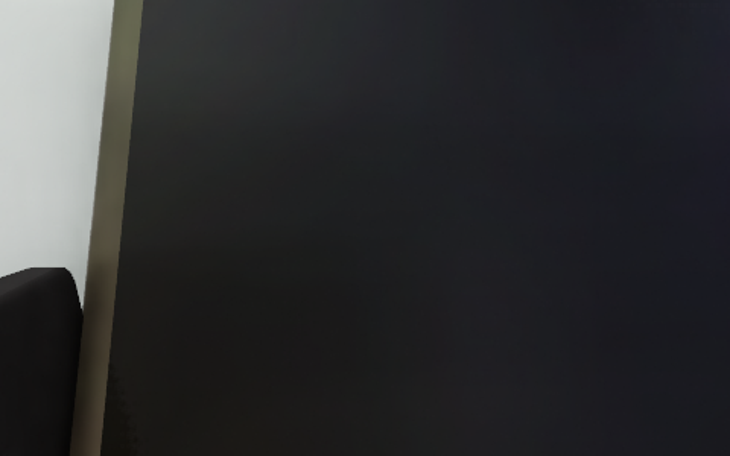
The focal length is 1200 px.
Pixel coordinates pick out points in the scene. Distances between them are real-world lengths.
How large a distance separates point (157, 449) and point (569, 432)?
0.029 meters

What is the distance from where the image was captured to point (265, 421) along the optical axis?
8.5cm

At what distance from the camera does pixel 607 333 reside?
0.085 metres

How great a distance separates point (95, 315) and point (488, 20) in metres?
0.037

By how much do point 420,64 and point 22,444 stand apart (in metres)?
0.039

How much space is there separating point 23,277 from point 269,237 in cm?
1.7

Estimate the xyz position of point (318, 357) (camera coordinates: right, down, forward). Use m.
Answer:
(-0.003, 0.009, 0.086)

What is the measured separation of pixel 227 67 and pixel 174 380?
0.024m

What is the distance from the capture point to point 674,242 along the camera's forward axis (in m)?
0.086

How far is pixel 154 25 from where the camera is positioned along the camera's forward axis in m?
0.096

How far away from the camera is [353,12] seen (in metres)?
0.095

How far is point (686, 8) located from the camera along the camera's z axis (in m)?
0.092

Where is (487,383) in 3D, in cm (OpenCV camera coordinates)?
(0.9, 1.1, 8.4)

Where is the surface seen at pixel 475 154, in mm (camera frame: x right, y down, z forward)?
(8, -6, 90)

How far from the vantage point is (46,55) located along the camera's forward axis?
132 mm

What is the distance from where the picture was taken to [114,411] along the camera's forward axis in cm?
8.6

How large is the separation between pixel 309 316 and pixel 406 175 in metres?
0.013

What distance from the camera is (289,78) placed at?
0.306 ft
